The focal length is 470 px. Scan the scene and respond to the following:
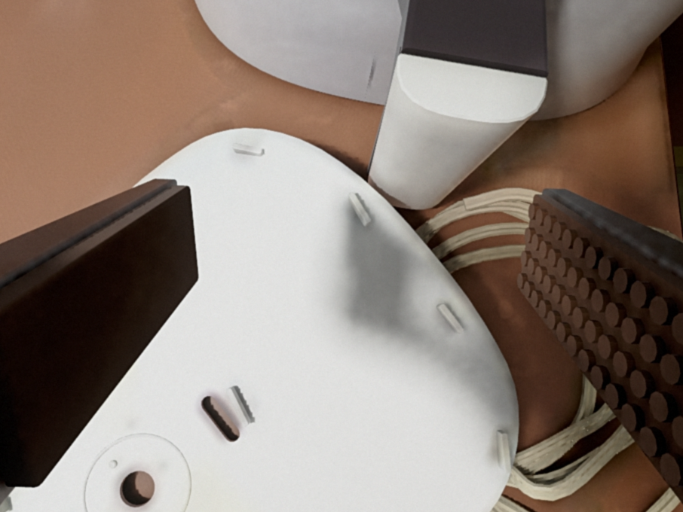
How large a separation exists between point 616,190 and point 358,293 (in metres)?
0.132

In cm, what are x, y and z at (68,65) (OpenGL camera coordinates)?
(-12.4, 8.7, -21.4)

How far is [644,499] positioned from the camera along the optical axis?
0.646 feet

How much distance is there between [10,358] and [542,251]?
0.253 feet

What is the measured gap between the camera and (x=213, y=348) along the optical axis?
19.2 centimetres

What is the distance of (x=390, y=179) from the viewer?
0.166m

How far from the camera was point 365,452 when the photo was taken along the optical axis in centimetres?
18.5

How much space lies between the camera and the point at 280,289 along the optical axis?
0.189m

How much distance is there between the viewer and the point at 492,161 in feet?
0.701

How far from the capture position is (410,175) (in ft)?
0.510

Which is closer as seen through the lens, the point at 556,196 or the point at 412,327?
the point at 556,196

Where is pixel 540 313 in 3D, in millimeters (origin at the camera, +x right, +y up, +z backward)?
(35, -10, -83)

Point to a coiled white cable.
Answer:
[522, 468]

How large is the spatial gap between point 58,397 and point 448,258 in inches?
6.88

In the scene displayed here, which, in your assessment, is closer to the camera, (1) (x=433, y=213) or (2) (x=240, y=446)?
(2) (x=240, y=446)

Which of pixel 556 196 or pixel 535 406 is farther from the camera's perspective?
pixel 535 406

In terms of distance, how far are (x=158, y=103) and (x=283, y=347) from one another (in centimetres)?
12.4

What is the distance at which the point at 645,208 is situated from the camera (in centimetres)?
21.3
